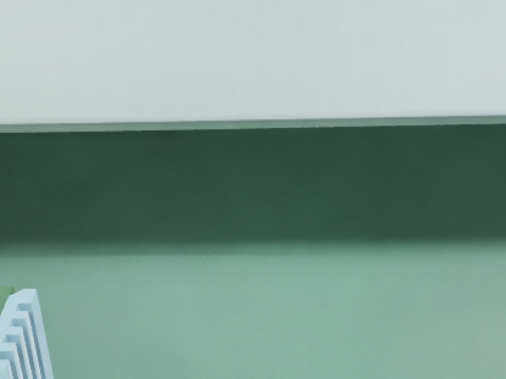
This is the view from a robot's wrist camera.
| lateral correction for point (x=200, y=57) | Left 42 millimeters |
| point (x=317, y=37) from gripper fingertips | 295 millimeters |
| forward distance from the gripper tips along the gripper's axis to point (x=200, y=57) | 285 millimeters |
